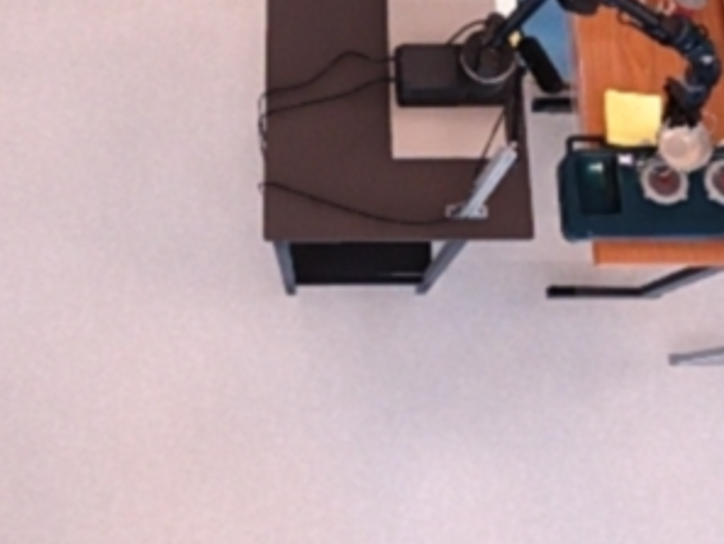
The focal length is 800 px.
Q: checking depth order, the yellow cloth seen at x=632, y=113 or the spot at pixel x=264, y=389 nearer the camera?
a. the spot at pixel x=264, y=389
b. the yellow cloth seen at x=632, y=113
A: b.
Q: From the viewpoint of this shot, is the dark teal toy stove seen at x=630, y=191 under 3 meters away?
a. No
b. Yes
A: b.
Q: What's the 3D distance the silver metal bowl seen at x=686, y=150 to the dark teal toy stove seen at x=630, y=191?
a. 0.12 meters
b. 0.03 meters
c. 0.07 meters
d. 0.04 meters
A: a.
